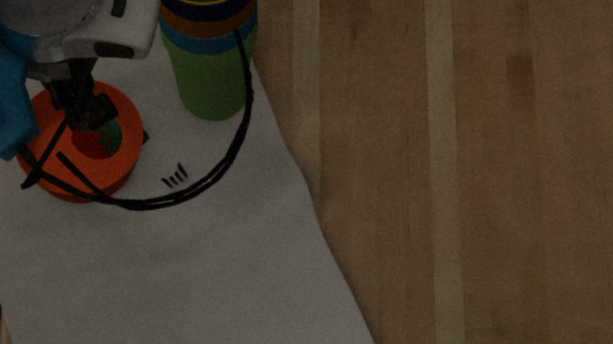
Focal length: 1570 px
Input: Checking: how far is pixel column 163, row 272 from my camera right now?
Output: 1.44 m
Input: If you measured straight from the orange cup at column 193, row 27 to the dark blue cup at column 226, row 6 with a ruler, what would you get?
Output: 0.04 m
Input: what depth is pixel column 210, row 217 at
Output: 1.46 m
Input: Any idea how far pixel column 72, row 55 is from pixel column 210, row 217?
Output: 0.29 m
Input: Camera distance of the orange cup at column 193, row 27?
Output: 1.33 m
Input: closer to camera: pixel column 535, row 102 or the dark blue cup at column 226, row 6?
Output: the dark blue cup at column 226, row 6
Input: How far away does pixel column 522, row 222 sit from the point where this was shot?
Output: 1.47 m
